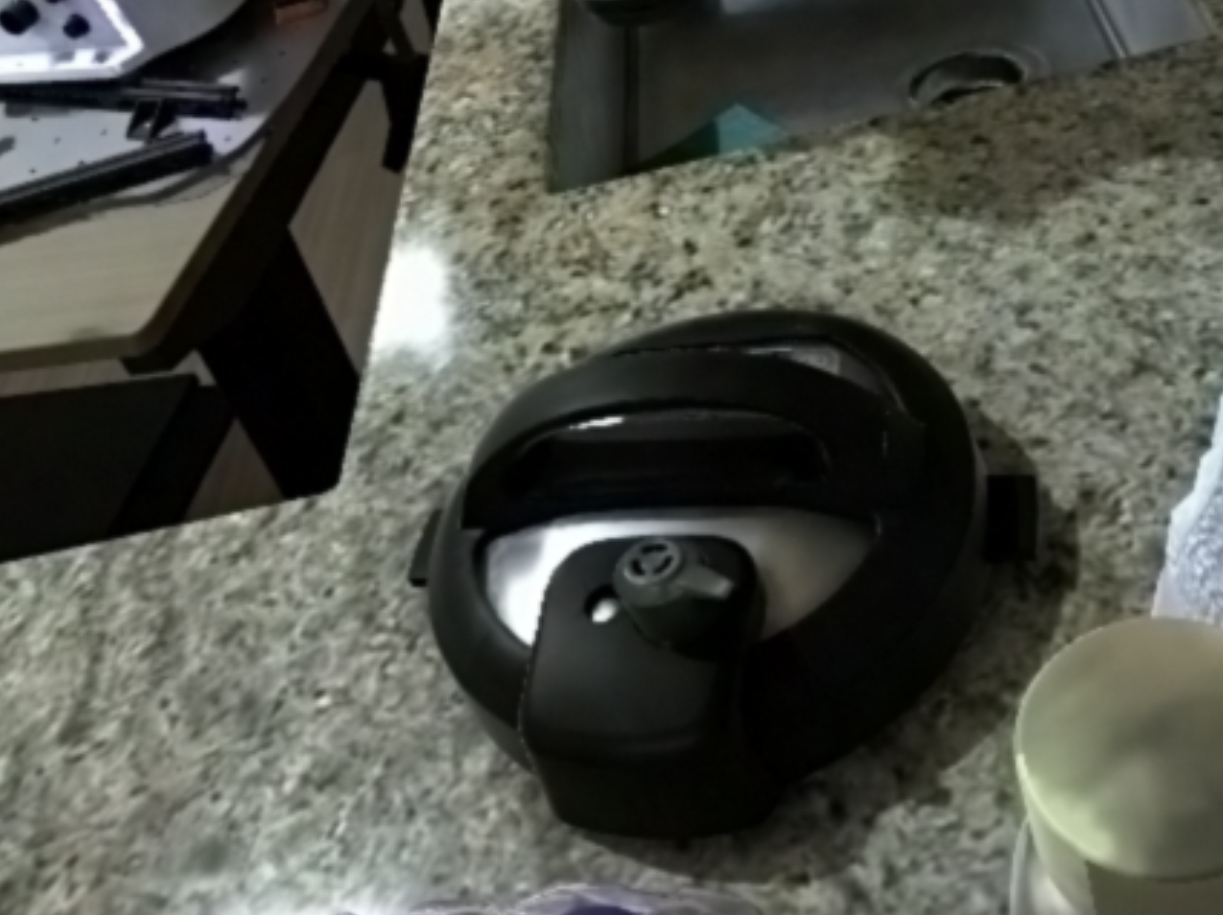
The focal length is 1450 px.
- Before I pick it up, is the black cooker lid at <671, 481> wider than 0.1 m? (yes/no)
- yes
- Camera distance of the black cooker lid at <671, 481>?
- 0.549 m
